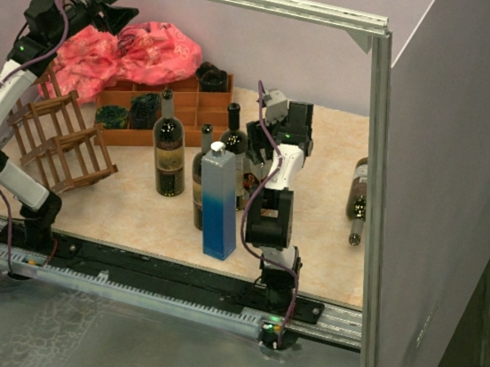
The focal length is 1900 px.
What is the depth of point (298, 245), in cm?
450.9
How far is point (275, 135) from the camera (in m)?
4.307
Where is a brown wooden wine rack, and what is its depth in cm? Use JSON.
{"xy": [49, 147], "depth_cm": 447.1}
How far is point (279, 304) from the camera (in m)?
4.291
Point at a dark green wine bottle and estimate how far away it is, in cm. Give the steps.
Location: (168, 180)
Edges: (153, 143), (184, 143)
Apparent size = 184 - 153 = 31 px
Physical size ≈ 7.4 cm
Distance from the camera = focal length × physical size / apparent size = 1900 × 7.4 / 31 = 453.5 cm
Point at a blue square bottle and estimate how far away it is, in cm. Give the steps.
Location: (216, 170)
Edges: (202, 205), (235, 205)
Apparent size = 235 - 202 = 33 px
Physical size ≈ 7.9 cm
Distance from the camera = focal length × physical size / apparent size = 1900 × 7.9 / 33 = 454.8 cm
